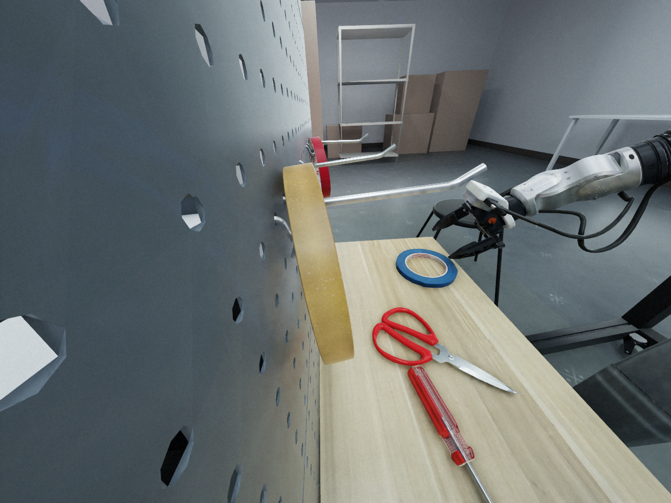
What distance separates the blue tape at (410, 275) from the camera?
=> Maybe 39.3 centimeters.
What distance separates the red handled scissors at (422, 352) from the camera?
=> Maybe 27.1 centimeters.
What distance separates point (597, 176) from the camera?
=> Maybe 29.0 centimeters.
